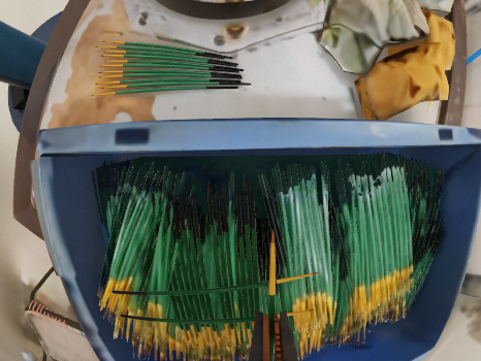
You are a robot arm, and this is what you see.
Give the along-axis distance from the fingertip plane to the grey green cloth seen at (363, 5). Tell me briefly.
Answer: 13.4 centimeters.
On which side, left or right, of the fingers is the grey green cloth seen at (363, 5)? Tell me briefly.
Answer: Looks like right.
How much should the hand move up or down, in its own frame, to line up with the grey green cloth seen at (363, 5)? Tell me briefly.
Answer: Nudge it 26.8 centimeters up.
